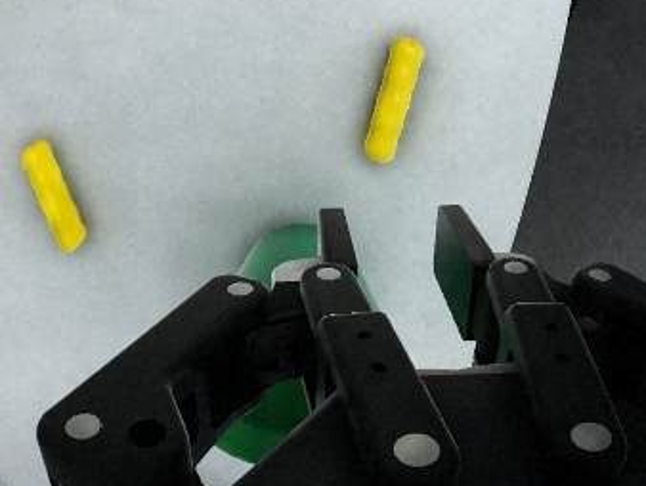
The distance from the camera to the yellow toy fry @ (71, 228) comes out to 26.7 centimetres.
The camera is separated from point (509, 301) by 12.0 centimetres.
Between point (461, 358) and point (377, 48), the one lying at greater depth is point (461, 358).
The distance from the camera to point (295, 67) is 24.2 centimetres.
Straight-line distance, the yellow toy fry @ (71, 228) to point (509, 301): 21.0 centimetres.
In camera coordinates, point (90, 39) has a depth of 23.4 centimetres.
